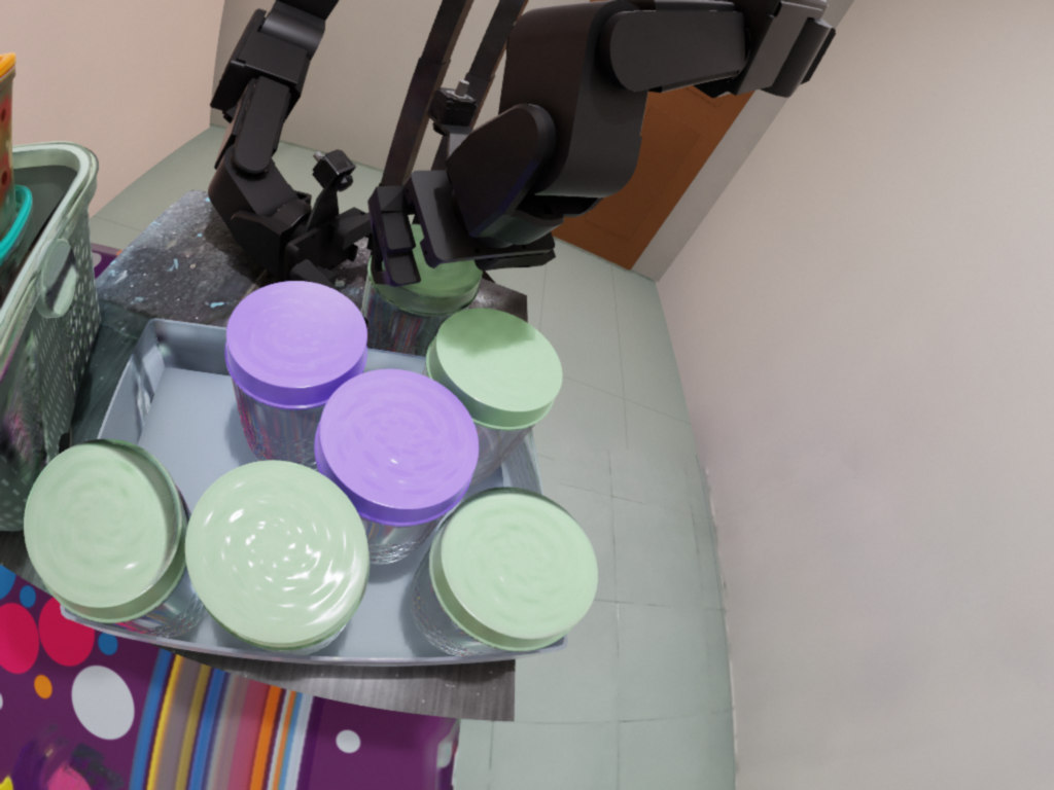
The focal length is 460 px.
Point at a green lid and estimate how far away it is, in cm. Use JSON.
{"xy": [492, 373], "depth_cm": 30.0}
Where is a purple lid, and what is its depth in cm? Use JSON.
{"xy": [391, 420], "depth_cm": 25.5}
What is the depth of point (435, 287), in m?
0.35
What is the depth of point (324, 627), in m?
0.18
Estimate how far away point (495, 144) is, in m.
0.22
